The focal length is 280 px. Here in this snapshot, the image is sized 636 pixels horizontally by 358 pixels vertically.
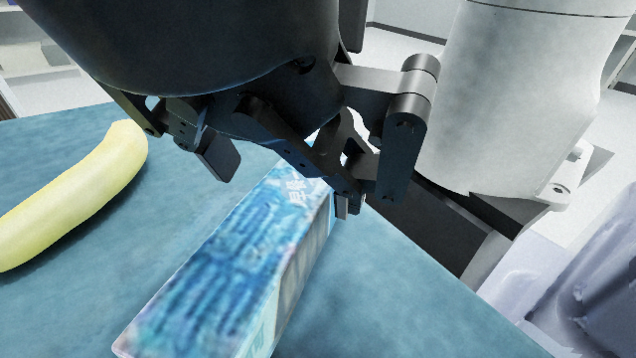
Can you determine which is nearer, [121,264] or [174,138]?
[174,138]

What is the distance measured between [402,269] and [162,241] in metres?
0.179

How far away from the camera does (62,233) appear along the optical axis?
7.79 inches

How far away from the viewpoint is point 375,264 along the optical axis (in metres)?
0.201

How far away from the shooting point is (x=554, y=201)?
0.235m

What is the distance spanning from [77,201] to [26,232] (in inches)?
1.25

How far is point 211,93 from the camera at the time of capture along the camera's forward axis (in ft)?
0.329

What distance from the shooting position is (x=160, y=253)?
20.3cm

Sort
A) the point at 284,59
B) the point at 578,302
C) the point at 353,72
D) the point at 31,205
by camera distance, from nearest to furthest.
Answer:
the point at 284,59, the point at 353,72, the point at 31,205, the point at 578,302

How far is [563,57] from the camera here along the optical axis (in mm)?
185

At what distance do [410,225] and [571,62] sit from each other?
0.623ft

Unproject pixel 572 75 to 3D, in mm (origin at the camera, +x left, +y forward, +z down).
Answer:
(-175, 192, -71)

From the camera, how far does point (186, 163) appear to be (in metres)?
0.289

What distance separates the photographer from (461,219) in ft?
0.822

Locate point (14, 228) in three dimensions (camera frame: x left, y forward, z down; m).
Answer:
(0.194, 0.179, 0.031)

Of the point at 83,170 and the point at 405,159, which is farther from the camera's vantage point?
the point at 83,170

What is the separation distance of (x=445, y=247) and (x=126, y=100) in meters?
0.280
